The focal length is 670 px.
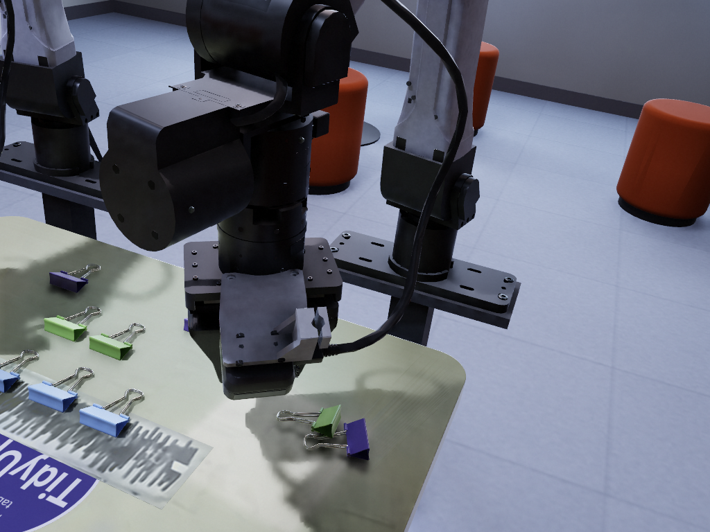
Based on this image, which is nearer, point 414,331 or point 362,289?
point 414,331

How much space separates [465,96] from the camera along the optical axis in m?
0.417

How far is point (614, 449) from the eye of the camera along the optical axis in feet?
5.314

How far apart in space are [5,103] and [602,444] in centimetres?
149.8

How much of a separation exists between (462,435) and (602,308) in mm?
846

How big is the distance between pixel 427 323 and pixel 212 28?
448 mm

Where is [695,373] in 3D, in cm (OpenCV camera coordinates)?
(98.0, 30.8, 193.3)

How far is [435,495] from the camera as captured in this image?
143.3 cm

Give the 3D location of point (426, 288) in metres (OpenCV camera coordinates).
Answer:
(0.072, 0.023, 0.684)

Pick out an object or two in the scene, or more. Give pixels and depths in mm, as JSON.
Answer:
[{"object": "purple clip", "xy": [67, 280], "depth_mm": 643}, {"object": "light blue clip", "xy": [45, 397], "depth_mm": 510}, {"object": "green clip", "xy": [325, 416], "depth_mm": 521}]

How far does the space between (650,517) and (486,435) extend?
384 millimetres

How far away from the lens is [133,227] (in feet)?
1.157

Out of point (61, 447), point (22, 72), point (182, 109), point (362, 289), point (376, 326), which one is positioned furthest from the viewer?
point (362, 289)

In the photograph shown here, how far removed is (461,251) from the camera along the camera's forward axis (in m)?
2.421

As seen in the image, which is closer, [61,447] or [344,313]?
[61,447]

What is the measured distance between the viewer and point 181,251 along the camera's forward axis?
219.6 cm

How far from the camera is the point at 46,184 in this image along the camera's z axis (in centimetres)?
80.3

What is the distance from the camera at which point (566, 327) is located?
2.062 meters
